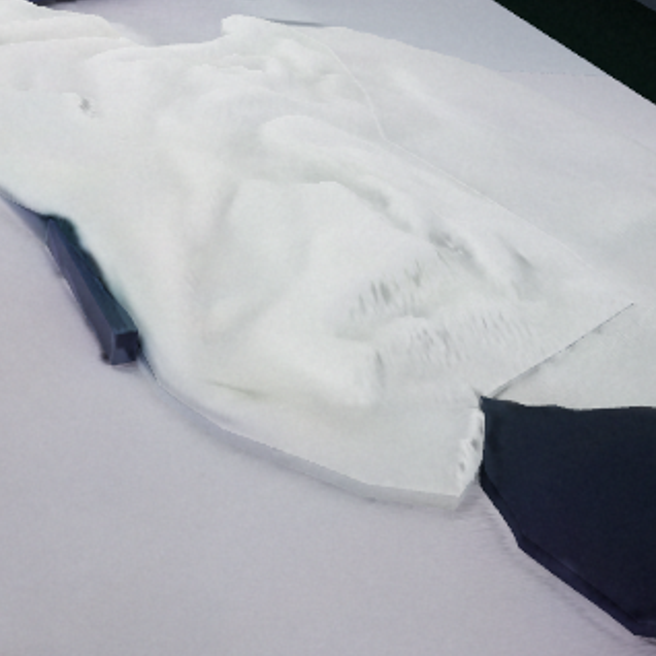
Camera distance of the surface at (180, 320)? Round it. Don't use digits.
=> three feet
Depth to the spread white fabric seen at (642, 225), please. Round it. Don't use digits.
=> five feet
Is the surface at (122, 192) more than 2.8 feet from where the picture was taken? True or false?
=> true
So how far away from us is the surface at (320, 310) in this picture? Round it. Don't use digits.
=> three feet
